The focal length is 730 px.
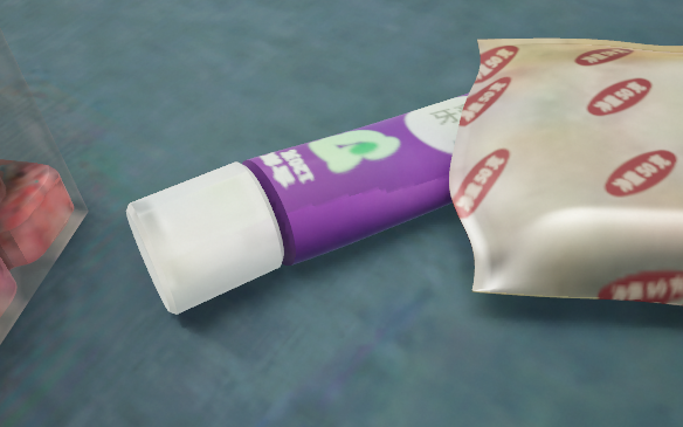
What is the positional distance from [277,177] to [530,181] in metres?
0.07

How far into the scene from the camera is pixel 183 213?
0.607ft

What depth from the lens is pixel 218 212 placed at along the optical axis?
0.614ft

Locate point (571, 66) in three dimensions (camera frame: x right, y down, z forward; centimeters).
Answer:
(6.7, -4.3, 21.5)

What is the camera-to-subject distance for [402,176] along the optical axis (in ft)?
0.68

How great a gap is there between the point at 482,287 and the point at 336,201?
45 millimetres

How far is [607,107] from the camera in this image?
201mm

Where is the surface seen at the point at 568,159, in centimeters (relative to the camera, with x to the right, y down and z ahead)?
(5.8, -1.4, 18.8)

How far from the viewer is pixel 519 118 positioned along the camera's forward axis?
205 mm

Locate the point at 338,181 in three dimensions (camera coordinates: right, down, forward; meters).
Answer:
(-0.001, -0.009, 0.199)

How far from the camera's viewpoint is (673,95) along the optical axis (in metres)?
0.20

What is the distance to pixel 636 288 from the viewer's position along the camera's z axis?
0.18 meters

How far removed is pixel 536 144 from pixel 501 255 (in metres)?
0.03

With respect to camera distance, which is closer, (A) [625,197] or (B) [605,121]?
(A) [625,197]

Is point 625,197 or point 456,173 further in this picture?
point 456,173

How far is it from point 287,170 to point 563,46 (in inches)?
3.91

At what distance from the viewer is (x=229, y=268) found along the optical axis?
0.19m

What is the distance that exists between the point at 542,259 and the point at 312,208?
6.0 cm

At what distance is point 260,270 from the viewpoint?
0.20 m

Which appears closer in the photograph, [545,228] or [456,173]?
[545,228]
